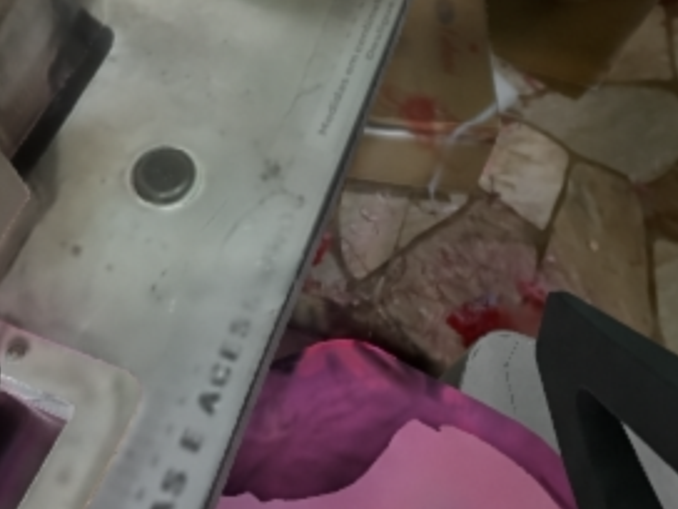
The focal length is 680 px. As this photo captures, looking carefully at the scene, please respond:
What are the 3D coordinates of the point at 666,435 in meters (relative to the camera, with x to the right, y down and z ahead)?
(0.037, 0.019, 0.086)

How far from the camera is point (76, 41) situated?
0.887 ft

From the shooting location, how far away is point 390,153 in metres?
1.024

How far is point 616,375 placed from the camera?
9.5 cm

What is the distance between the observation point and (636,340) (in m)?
0.095

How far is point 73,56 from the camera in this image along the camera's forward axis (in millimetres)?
273

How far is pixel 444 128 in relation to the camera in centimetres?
95.0

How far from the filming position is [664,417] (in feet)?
0.282

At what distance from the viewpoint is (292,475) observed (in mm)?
359

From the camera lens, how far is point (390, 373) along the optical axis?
389mm
